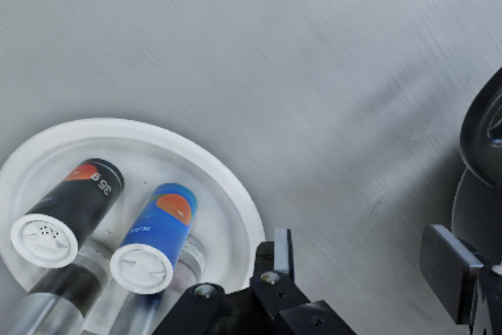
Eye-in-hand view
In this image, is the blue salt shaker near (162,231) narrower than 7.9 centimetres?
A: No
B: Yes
B
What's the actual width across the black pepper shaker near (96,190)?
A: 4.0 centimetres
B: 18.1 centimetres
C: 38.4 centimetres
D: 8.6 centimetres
A
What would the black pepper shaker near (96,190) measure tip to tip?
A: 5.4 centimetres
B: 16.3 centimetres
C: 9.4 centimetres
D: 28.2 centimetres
C
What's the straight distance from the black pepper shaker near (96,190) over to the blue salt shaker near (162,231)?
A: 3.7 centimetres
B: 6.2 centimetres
B
